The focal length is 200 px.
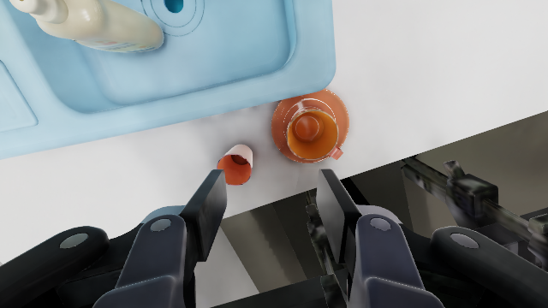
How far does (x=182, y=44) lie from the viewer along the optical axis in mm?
197

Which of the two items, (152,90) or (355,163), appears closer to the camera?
(152,90)

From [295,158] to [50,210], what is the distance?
1.281 ft

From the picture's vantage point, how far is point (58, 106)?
16.1cm

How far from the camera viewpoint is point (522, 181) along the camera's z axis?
1.01 m

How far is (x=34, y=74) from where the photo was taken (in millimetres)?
153

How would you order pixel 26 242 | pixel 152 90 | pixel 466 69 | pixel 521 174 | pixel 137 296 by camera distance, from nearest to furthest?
1. pixel 137 296
2. pixel 152 90
3. pixel 466 69
4. pixel 26 242
5. pixel 521 174

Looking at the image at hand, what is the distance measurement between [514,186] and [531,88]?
3.991 ft

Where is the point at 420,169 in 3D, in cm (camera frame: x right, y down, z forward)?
(23.2, 2.5, 31.8)

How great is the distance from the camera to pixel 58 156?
28.4 centimetres

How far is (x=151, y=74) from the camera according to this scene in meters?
0.21

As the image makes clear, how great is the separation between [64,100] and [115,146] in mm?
127

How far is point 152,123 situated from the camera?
16.5cm

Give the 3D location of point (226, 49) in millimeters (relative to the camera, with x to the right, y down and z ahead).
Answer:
(-47, -103, 197)

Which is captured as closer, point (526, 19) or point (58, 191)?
point (526, 19)

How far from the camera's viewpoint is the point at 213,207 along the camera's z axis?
8.2cm

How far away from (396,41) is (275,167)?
8.26 inches
